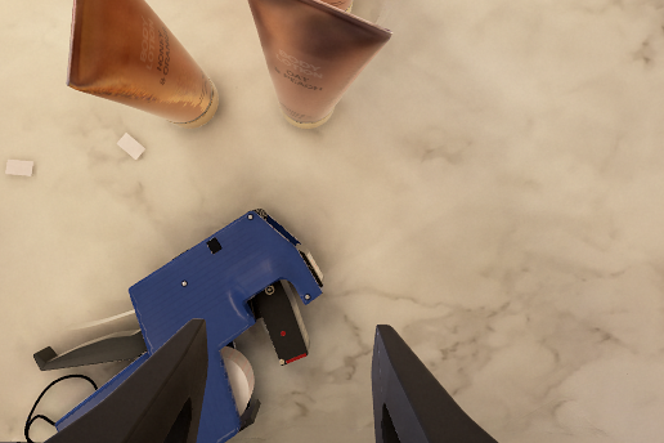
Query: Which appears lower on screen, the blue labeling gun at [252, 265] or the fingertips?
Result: The fingertips are lower in the picture.
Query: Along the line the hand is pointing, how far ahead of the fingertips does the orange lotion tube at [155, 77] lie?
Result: The fingertips would draw level with the orange lotion tube at [155, 77] after a forward move of 18.8 cm.
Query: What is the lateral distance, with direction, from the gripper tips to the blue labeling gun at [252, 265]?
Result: The lateral move that lines the hand up with the blue labeling gun is 3.7 cm to the left.
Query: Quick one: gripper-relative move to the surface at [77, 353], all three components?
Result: Reaching the surface at [77, 353] means the fingers travel 16.8 cm to the left, 20.0 cm down and 19.0 cm forward.
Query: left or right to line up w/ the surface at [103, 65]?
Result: Aligning the TCP with the surface at [103, 65] requires a shift to the left.
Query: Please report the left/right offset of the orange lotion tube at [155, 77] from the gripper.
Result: The left/right gap between the gripper fingers and the orange lotion tube at [155, 77] measures 8.4 cm to the left.
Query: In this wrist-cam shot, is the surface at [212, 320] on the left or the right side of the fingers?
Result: With respect to the fingers, the surface at [212, 320] is located on the left.
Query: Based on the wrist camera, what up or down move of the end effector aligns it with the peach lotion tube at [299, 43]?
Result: Looking through the wrist camera, the vertical separation between the gripper's forward line and the peach lotion tube at [299, 43] is 3.3 cm up.
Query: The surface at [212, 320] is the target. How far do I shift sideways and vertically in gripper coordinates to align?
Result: In the end effector's frame, pointing the fingers straight at the surface at [212, 320] calls for a shift of 6.5 cm to the left and 16.5 cm down.
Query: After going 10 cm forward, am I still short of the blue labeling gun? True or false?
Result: true
